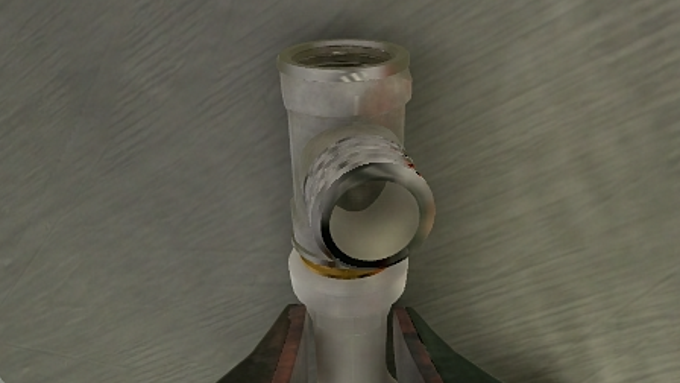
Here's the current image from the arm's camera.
Point 521,99 vs the metal pipe fitting located at 346,157, which is nearer the lens? Reply in plain English. The metal pipe fitting located at 346,157 is in front.
What's the depth to point 510,34? Reply in plain English. Looks like 12.1 cm.
Let me know the depth of point 480,215. Reply in plain English. Roughly 13.7 cm.
Which would the camera see as farther away: point 38,239 or point 477,370? Reply in plain English. Point 38,239 is deeper.
Tell me the distance from the viewpoint to point 140,192. Reply in plain English. I'd estimate 16.4 cm.
